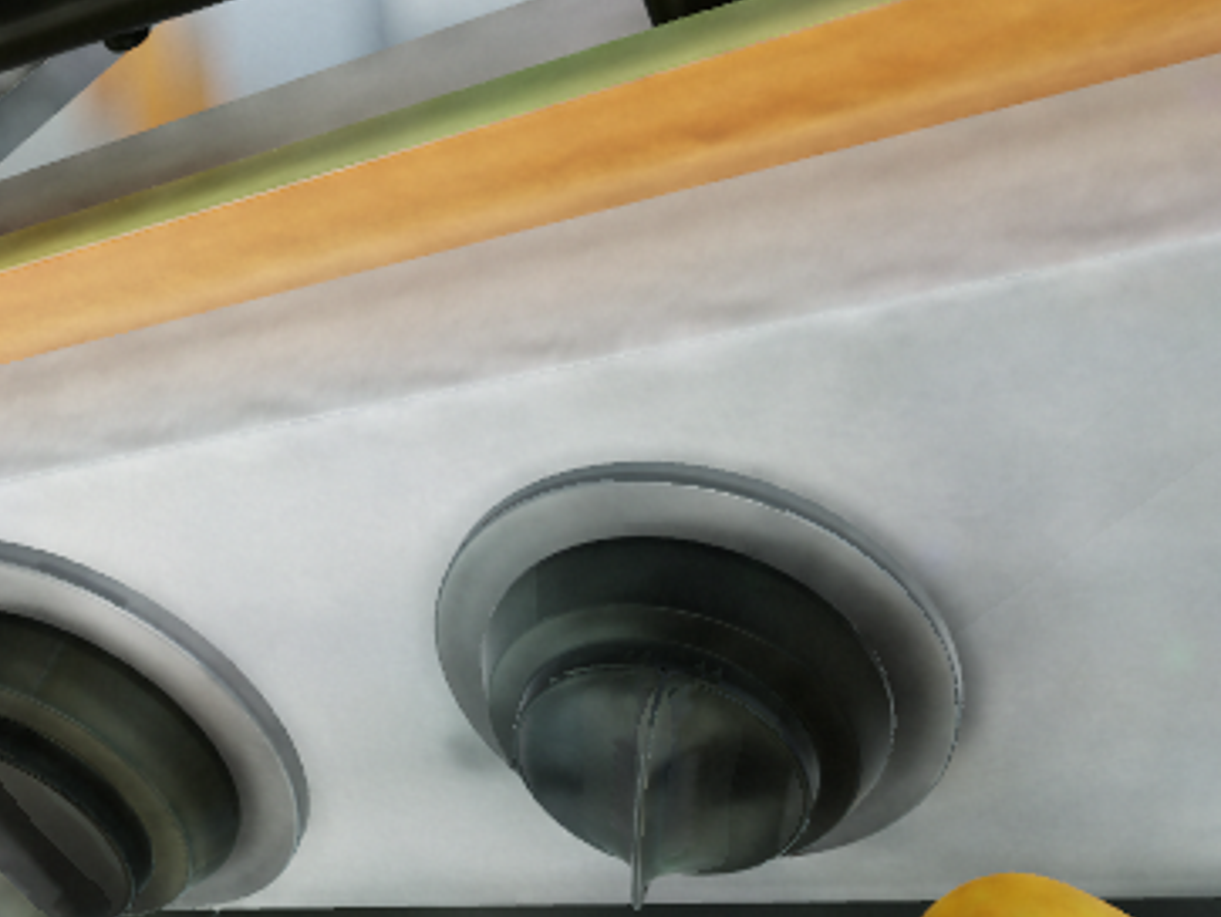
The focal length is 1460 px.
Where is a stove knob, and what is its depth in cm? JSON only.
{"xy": [666, 713], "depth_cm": 12.0}
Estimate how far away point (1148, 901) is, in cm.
14.1
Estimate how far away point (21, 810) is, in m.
0.158
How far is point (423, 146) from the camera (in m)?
0.127
